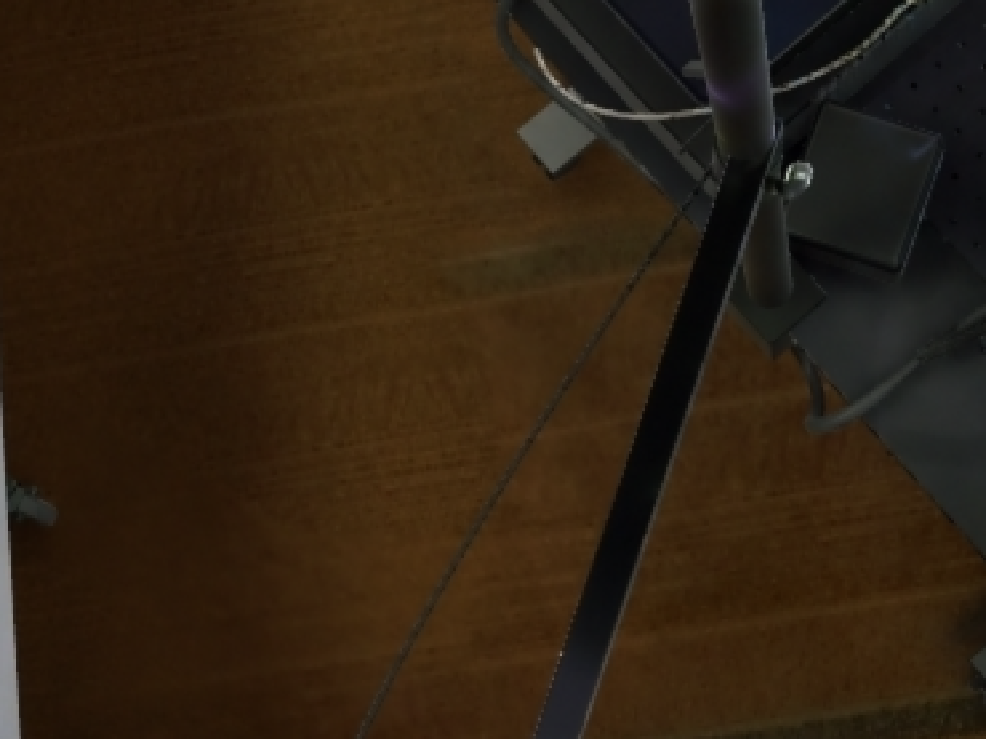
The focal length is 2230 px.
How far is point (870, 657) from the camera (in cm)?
247.0
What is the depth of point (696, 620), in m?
2.500
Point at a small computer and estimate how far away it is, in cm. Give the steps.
Location: (867, 201)
Opposite edges: (834, 266), (884, 117)
Size in pixels = sqrt((884 - 834)**2 + (266 - 117)**2) = 157 px
Real size ~ 11.9 cm
Depth = focal length * real size / size in pixels = 2230 * 11.9 / 157 = 169.0 cm
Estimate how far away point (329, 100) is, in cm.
268.8
